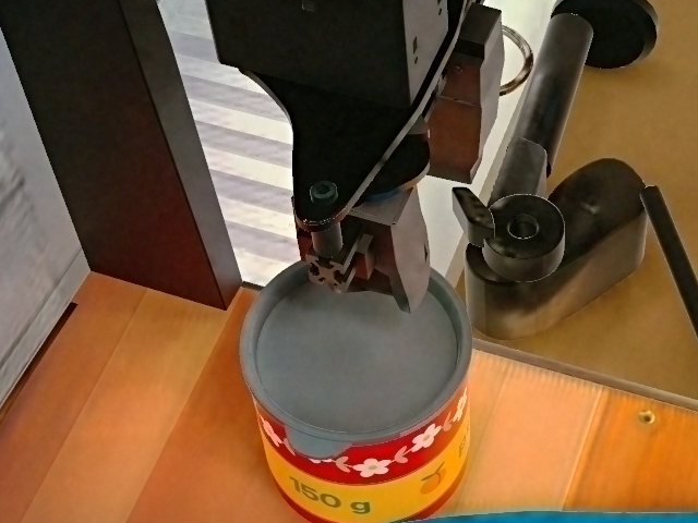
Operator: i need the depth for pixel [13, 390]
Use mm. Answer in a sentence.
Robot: It's 483 millimeters away.
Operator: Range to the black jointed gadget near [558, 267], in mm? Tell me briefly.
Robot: 564 millimeters or so.
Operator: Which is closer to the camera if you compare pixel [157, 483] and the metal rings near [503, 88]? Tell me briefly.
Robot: pixel [157, 483]
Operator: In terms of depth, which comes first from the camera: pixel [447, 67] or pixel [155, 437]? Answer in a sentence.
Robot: It's pixel [447, 67].
